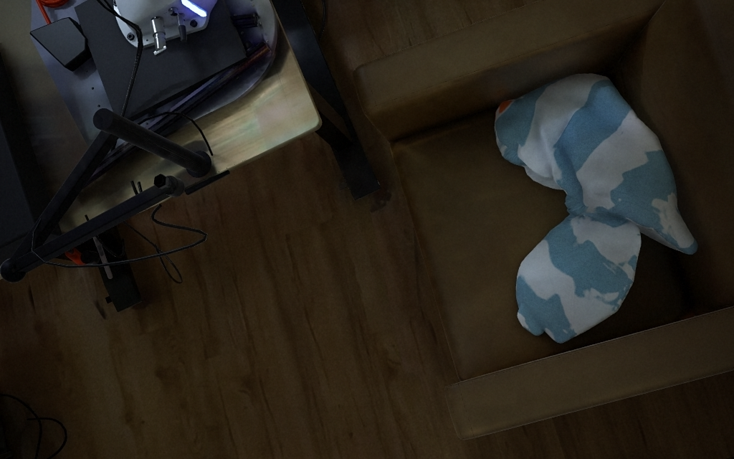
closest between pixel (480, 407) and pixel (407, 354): pixel (480, 407)
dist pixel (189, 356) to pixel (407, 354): 0.6 m
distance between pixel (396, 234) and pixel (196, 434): 0.8 m
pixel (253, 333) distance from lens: 2.5 m
